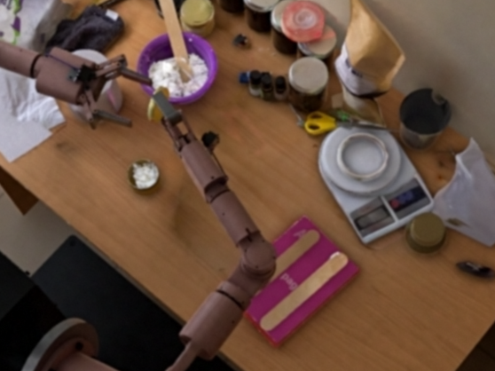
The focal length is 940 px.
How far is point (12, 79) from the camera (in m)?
1.889
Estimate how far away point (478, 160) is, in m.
1.663
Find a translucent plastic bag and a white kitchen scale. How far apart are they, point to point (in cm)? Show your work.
Translucent plastic bag: at (475, 205), depth: about 170.3 cm
White kitchen scale: at (375, 212), depth: about 176.8 cm
Offset across the image: about 17.2 cm
Depth offset = 176.8 - 170.3 = 6.5 cm
Straight-line distance = sqrt(offset across the image^2 + depth offset^2) = sqrt(17.2^2 + 6.5^2) = 18.4 cm
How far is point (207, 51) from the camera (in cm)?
186.1
